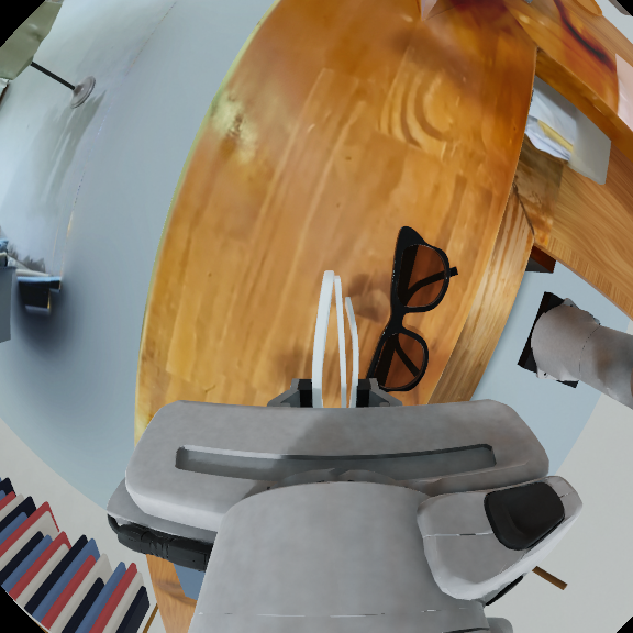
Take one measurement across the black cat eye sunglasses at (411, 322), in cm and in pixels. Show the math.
Actual size ≈ 14.4 cm
Edge pixels: (395, 391), (430, 245)
Apparent size = √((430 - 395)² + (391 - 245)²) = 150 px
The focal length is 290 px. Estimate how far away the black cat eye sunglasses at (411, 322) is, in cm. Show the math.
Distance = focal length × actual size / apparent size = 290 × 14.4 / 150 = 27.8 cm
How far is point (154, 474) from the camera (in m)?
0.094
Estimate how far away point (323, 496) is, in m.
0.067
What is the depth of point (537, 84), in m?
0.398
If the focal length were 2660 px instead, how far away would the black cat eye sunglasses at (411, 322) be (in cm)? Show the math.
Distance = focal length × actual size / apparent size = 2660 × 14.4 / 150 = 255.4 cm
